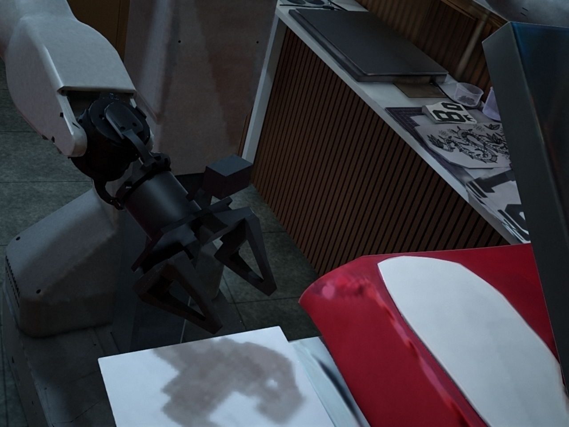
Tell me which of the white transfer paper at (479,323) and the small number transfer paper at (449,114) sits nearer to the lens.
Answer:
the white transfer paper
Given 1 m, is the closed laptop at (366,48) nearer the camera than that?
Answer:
no
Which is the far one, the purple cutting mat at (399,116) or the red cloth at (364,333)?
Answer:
the purple cutting mat
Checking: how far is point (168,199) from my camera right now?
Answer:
0.64 m
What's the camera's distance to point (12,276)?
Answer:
1.48 m
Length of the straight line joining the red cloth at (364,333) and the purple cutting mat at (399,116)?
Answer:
0.71 m
